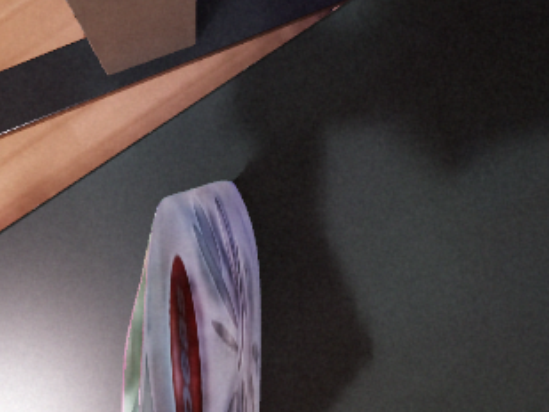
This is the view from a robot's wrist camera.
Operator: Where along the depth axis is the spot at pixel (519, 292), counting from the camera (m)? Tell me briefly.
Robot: Looks like 0.392 m.
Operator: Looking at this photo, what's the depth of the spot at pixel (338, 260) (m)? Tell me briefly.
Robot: The depth is 0.383 m.
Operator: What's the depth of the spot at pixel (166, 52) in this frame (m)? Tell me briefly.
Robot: Maybe 1.030 m.
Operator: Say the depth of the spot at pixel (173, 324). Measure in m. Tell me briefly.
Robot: Roughly 0.219 m.
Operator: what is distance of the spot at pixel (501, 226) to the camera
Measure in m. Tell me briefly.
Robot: Around 0.392 m.
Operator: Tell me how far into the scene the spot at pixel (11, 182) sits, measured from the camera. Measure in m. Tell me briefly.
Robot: Around 1.102 m.
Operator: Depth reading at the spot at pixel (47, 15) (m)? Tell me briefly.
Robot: Its depth is about 1.115 m.
